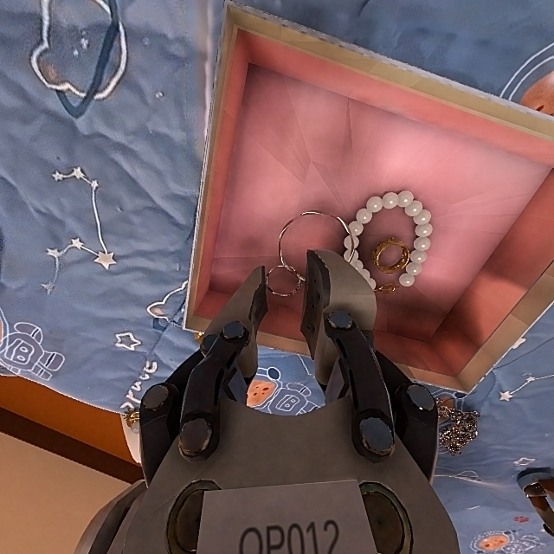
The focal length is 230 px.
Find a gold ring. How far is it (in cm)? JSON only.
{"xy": [384, 245], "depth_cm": 15.7}
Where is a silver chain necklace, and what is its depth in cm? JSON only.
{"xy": [464, 441], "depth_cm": 25.8}
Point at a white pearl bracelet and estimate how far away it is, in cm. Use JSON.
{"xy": [416, 209], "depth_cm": 14.6}
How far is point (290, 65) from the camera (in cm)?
11.4
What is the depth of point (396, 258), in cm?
17.2
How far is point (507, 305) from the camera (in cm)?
14.9
